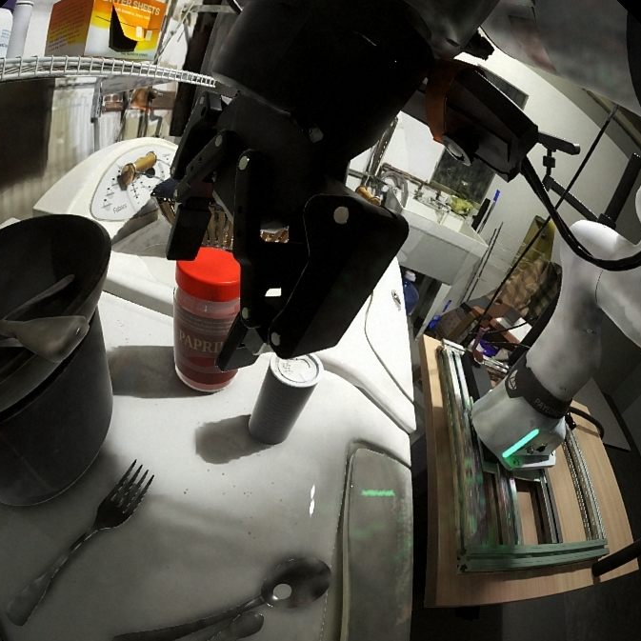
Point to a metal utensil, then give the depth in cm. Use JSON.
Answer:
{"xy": [247, 625], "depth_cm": 13.6}

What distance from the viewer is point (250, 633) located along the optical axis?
0.132 meters

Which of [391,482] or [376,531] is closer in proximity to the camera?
[376,531]

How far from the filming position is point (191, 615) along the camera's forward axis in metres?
0.131

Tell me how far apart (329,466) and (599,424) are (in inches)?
37.71

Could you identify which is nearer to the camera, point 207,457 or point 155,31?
point 207,457

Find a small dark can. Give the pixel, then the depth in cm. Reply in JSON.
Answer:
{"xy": [277, 391], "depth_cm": 22.3}

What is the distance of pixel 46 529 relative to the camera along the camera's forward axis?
130 millimetres

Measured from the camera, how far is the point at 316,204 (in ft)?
0.291

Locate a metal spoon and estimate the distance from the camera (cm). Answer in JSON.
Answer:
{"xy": [300, 573], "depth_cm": 17.7}

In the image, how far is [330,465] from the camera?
273 mm

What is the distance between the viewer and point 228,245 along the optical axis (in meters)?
0.501

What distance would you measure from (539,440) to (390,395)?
10.91 inches

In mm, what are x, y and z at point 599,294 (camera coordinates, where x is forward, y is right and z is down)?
(303, 379, -40)

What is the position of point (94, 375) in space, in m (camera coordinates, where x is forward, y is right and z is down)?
(0.174, -0.156, 0.036)

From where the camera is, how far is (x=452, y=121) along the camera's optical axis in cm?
12.9

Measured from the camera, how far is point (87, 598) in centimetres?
10.8

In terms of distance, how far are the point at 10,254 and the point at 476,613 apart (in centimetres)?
157.2

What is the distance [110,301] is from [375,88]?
0.393 metres

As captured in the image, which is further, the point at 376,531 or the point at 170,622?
the point at 376,531
